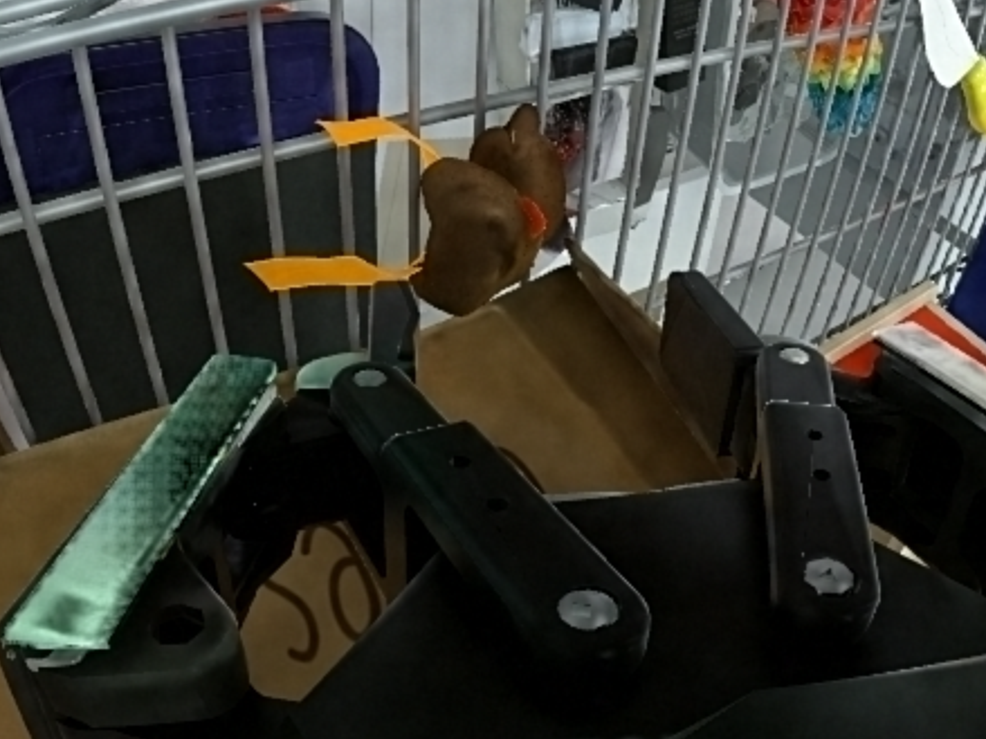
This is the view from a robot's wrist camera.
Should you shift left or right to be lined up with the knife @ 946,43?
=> right
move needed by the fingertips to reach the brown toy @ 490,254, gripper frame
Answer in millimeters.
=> 6mm left, 2mm up, 30mm forward
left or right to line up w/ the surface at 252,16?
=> left
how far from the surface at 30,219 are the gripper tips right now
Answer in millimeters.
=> 116mm
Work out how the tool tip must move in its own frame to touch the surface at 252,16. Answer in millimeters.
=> 60mm left, 58mm up, 34mm forward
